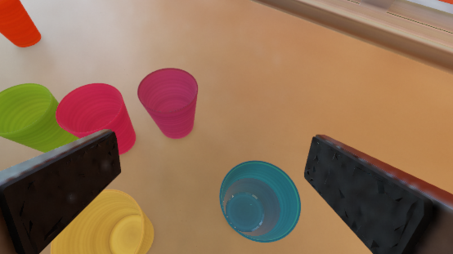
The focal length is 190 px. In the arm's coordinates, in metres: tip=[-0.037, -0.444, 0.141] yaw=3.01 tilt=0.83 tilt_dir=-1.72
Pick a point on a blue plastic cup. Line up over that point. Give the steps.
Blue plastic cup: at (265, 212)
Where the gripper would land: (209, 211)
Offset right in the image ≈ 0.061 m
Offset up in the image ≈ -0.007 m
Image right, in the arm's axes = (cos(yaw), sin(yaw)) = (cos(3.01), sin(3.01)) = (-0.991, 0.131)
Image up, in the arm's axes = (-sin(yaw), cos(yaw)) = (-0.131, -0.991)
Move = offset right × image right + offset up × image up = 0.061 × (-0.991, 0.131) + (-0.007) × (-0.131, -0.991) = (-0.060, 0.015) m
New position = tip + move = (-0.037, -0.444) + (-0.060, 0.015) = (-0.097, -0.429) m
Distance to move = √((-0.060)² + 0.015²) = 0.062 m
Already lined up (within 0.02 m)? 0.062 ≥ 0.02, so no
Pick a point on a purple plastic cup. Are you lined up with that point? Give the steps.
Purple plastic cup: at (174, 101)
Where the gripper would land: (209, 211)
Offset right in the image ≈ -0.061 m
Offset up in the image ≈ 0.161 m
Image right, in the arm's axes = (cos(yaw), sin(yaw)) = (cos(3.01), sin(3.01)) = (-0.991, 0.131)
Image up, in the arm's axes = (-sin(yaw), cos(yaw)) = (-0.131, -0.991)
Move = offset right × image right + offset up × image up = -0.061 × (-0.991, 0.131) + 0.161 × (-0.131, -0.991) = (0.039, -0.168) m
New position = tip + move = (-0.037, -0.444) + (0.039, -0.168) = (0.002, -0.612) m
Distance to move = √(0.039² + (-0.168)²) = 0.172 m
Lined up (within 0.02 m)? 0.172 ≥ 0.02, so no
